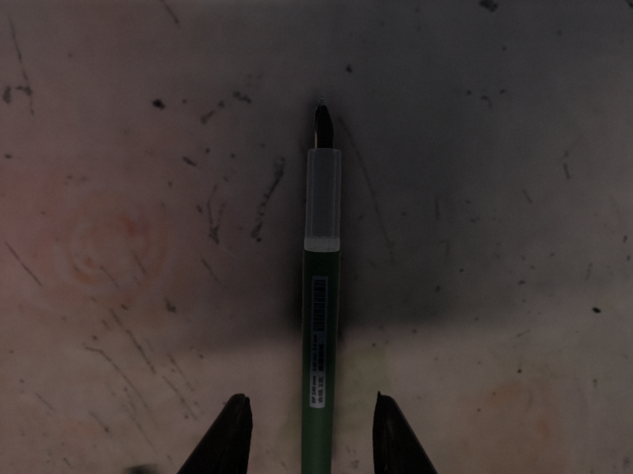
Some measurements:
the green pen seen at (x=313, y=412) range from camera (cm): 12
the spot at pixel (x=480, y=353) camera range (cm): 13
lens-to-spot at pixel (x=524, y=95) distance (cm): 12
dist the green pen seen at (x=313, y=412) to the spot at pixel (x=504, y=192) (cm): 9
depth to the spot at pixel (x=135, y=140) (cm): 12
